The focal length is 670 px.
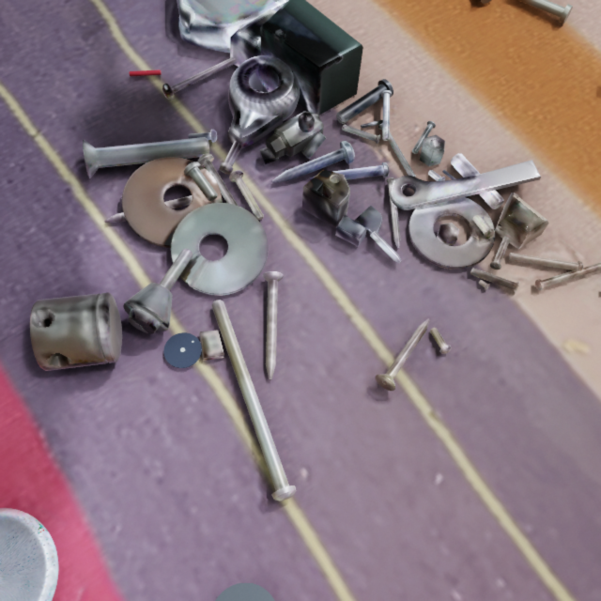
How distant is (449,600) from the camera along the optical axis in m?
0.160

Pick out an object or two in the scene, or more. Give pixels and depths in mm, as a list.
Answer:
- large grey washer (247,254): 195 mm
- brown washer (163,220): 198 mm
- steel washer (464,253): 198 mm
- long metal pin (250,401): 175 mm
- metal fastener (271,338): 184 mm
- angular metal fitting (323,198): 194 mm

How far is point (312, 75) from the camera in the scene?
0.207 metres

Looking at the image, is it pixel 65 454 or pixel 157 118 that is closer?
pixel 65 454

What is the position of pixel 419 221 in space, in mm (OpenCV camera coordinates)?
(36, -24, 202)

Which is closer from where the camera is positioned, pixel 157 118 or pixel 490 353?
pixel 490 353

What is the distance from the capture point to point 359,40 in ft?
0.778

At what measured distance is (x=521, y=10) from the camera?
9.66 inches

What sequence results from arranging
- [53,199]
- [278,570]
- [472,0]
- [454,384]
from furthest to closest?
[472,0], [53,199], [454,384], [278,570]

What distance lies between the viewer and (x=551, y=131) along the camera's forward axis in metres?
0.221

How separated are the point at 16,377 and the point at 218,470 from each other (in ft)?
0.200

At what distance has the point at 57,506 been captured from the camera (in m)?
0.167

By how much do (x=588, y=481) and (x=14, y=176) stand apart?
0.189m

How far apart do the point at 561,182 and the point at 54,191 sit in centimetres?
15.9

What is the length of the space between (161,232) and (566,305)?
0.395 feet

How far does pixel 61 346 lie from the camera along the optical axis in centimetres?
16.8

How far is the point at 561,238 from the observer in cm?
20.4

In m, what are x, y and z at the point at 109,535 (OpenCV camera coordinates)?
(-0.047, 0.058, 0.164)
